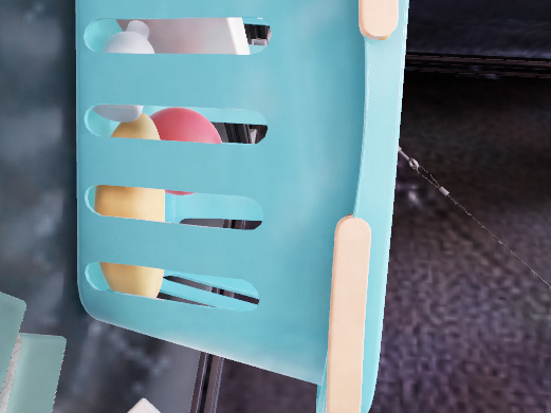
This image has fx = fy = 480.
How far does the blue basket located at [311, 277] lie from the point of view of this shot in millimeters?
177 millimetres.
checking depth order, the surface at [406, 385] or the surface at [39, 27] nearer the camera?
The surface at [39, 27].
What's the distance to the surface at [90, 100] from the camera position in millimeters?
196 millimetres.
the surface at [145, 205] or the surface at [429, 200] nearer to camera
The surface at [145, 205].
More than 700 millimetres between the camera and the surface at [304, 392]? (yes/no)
No.
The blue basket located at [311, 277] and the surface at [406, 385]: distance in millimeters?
315 millimetres.
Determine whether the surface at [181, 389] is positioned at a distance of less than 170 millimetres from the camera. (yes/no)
No.
